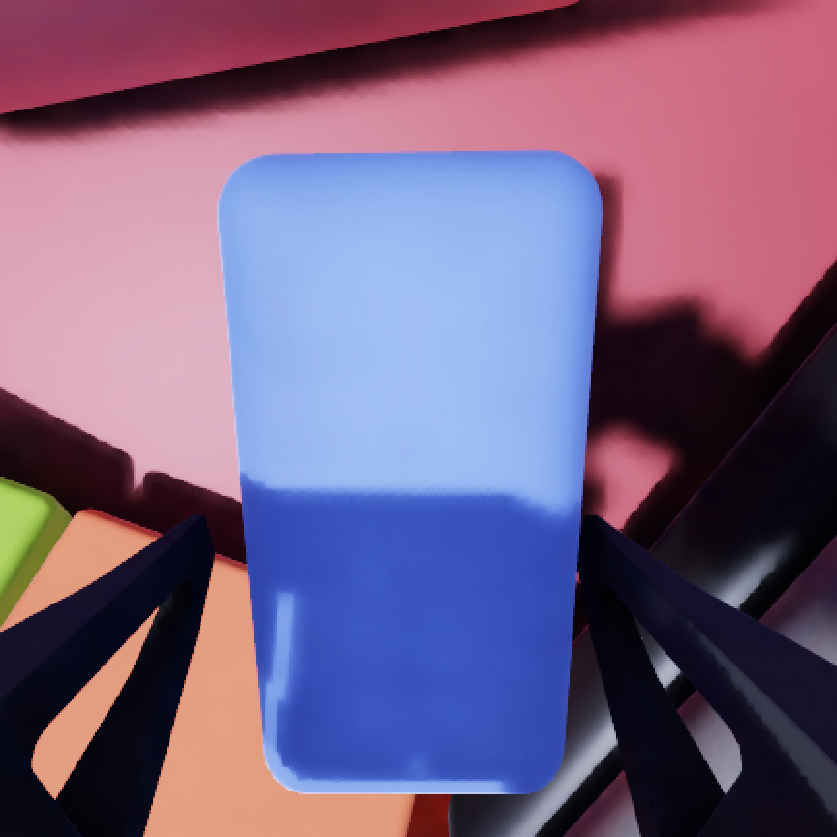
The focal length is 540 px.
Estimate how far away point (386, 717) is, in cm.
12.3
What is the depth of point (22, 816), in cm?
7.0
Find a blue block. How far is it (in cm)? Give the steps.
Pixel: (438, 684)
Endpoints: (409, 151), (409, 793)
Apparent size = 793 - 151 = 642 px
Actual size ≈ 13.9 cm
Depth = focal length × actual size / apparent size = 540 × 13.9 / 642 = 11.7 cm
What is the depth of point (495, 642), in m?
0.118
